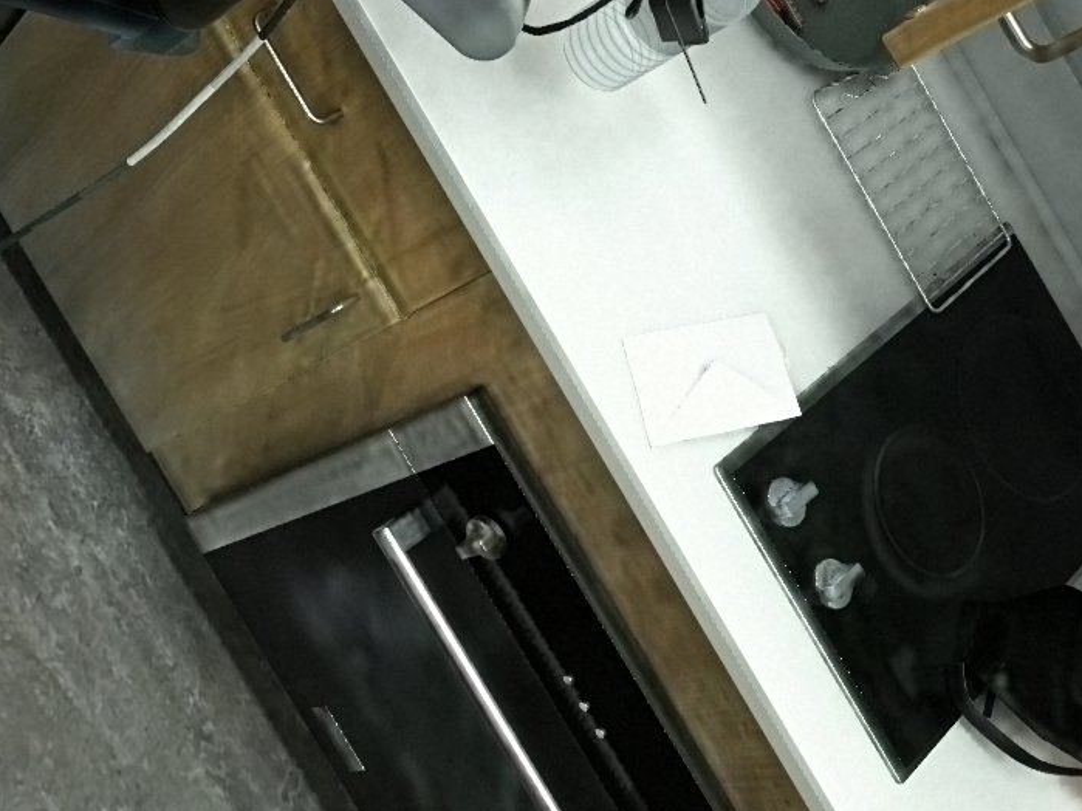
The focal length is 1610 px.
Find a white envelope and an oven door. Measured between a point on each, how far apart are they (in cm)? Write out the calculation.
White envelope: pixel (700, 376), depth ≈ 130.9 cm
Oven door: pixel (358, 530), depth ≈ 158.0 cm
Difference in the image plane ≈ 32.3 cm
Depth difference = 158.0 − 130.9 = 27.1 cm
Distance = √(difference in the image plane² + depth difference²) = √(32.3² + 27.1²) = 42.2 cm
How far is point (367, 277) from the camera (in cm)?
141.7
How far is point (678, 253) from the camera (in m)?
1.34
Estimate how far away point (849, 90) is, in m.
1.50
